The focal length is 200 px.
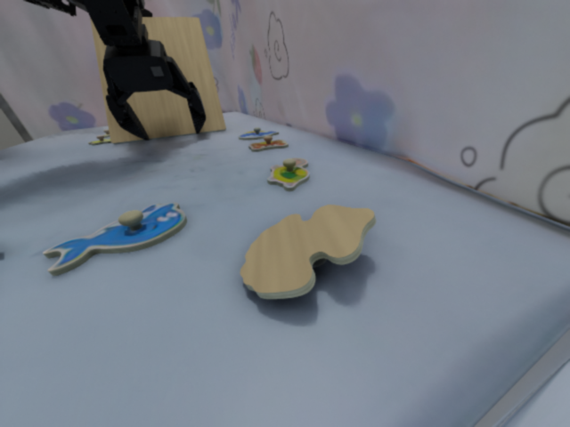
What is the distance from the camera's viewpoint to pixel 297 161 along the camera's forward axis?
0.228 meters

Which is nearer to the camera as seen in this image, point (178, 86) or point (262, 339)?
point (262, 339)

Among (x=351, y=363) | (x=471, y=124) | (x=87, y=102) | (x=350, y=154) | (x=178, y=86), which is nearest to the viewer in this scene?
(x=351, y=363)

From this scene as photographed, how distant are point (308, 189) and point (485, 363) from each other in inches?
5.34

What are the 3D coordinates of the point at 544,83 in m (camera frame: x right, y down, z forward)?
(0.133, -0.067, 0.104)

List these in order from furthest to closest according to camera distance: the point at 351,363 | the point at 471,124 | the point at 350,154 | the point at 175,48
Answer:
the point at 175,48, the point at 350,154, the point at 471,124, the point at 351,363

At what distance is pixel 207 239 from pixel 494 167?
0.192 meters

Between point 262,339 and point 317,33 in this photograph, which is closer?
point 262,339

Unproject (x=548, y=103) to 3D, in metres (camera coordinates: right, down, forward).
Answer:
(0.136, -0.057, 0.105)

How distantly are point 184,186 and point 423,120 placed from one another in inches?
8.96

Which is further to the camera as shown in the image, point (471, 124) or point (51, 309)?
point (471, 124)

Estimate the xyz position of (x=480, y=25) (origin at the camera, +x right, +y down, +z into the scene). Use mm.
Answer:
(116, -112, 120)

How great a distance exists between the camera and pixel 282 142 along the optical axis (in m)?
0.310

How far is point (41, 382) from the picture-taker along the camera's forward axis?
65 mm

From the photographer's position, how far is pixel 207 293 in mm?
91

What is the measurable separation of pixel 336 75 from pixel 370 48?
0.066m

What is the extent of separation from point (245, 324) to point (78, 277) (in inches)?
3.76

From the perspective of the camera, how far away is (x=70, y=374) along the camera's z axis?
67mm

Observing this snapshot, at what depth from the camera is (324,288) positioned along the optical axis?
8.8 cm

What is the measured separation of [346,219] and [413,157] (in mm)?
162

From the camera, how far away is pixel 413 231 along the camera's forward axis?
117mm

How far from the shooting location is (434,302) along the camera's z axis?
0.079m

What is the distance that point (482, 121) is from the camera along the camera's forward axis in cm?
13.4
